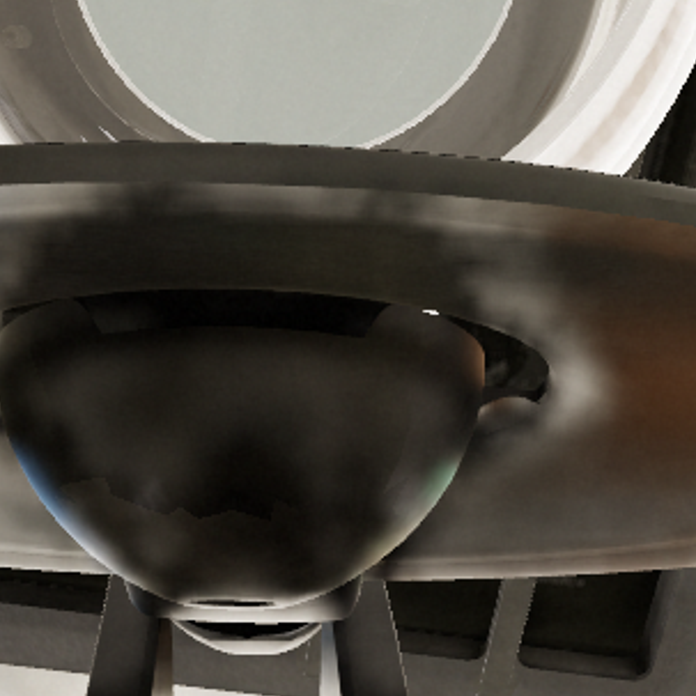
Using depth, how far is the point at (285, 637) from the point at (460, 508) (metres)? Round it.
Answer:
~0.08m
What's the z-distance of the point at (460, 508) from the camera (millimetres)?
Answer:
About 94mm from the camera.
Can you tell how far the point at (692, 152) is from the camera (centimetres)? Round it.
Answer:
I'd estimate 32cm.
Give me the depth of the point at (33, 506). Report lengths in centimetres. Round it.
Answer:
9cm or so.
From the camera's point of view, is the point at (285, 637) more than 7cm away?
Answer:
Yes
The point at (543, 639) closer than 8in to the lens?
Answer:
No
